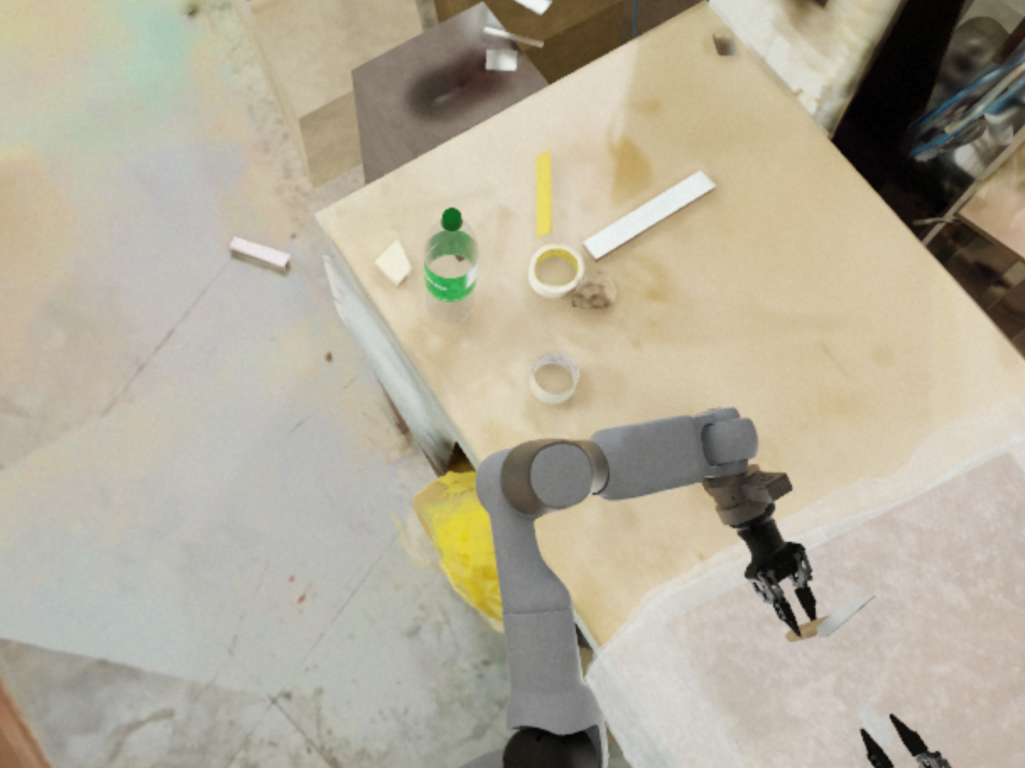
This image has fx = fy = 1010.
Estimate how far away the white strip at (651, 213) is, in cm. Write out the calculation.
Real size ≈ 27.8 cm
Endpoints: (587, 253), (709, 179)
Size in pixels = √((709 - 587)² + (253 - 179)²) = 143 px
Depth = focal length · real size / size in pixels = 1010 · 27.8 / 143 = 196.3 cm
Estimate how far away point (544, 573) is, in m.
1.237
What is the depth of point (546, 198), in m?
1.920
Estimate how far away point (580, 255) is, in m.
1.848
